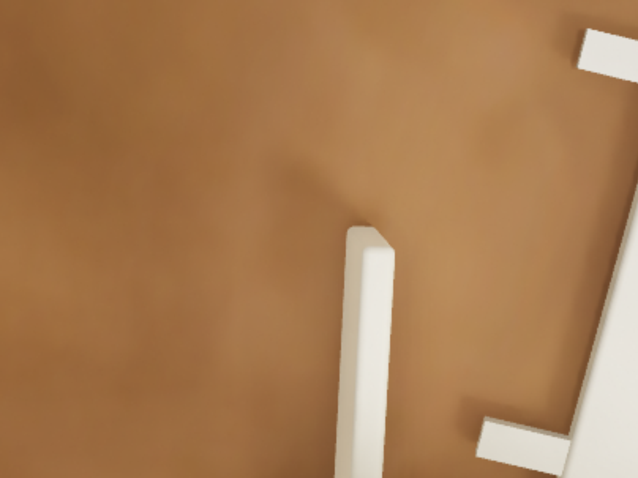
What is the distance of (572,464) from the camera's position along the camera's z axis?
0.435 feet

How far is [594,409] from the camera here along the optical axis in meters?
0.131

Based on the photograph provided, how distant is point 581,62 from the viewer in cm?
12.5

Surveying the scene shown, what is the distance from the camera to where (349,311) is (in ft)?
0.423

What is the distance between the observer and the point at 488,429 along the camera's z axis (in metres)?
0.133

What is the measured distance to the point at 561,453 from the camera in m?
0.133

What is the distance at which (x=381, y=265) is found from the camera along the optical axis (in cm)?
12.2

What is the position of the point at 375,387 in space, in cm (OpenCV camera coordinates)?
(0.6, 1.5, 12.4)

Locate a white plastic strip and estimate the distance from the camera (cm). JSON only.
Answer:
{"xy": [368, 368], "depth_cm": 12.4}

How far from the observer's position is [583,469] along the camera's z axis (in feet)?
0.435
